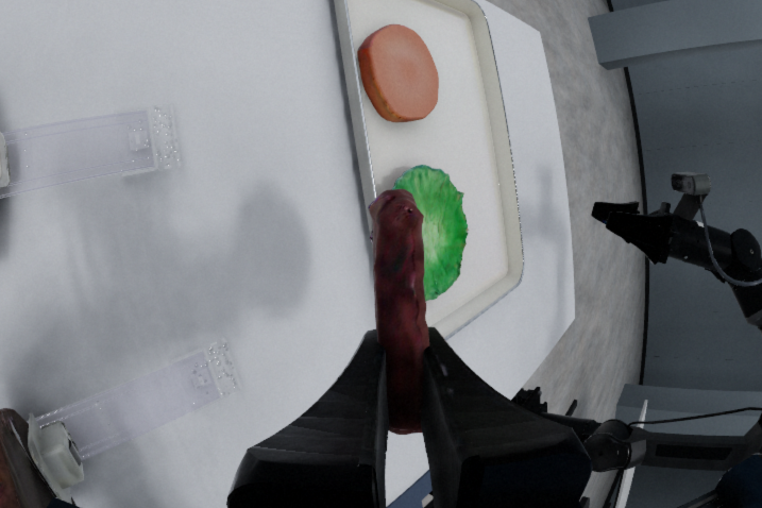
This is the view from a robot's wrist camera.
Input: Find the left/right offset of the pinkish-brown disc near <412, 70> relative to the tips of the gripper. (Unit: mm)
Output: Right: 25 mm.
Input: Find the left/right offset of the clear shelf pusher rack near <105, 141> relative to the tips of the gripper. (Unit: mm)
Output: Left: 156 mm.
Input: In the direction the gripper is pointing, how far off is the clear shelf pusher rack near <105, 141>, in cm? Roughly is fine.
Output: 8 cm.
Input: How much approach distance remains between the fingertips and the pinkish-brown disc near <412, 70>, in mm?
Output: 266 mm.
